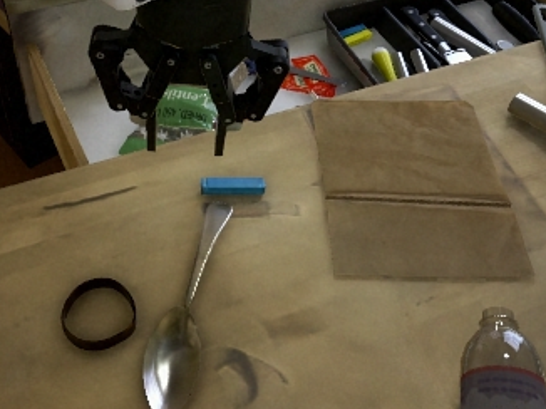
I'd like to know the width of the brown paper. Tell me briefly. roughly 164mm
Which one is more distant from the lens: the black ring band or the brown paper? Tell me briefly. Probably the brown paper.
How far does the camera sit from the metal spoon seen at column 171, row 367? Answer in a sentence. The camera is 508mm from the metal spoon seen at column 171, row 367.
how wide would u say the black ring band is
Tell me briefly. Somewhere near 57mm.
